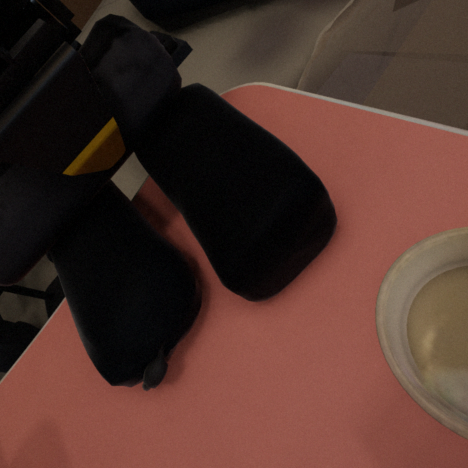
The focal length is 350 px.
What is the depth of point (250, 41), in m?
0.82
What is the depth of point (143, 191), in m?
0.30
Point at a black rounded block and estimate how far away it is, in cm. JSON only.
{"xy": [277, 209], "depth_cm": 13.8}
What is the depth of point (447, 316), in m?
0.16
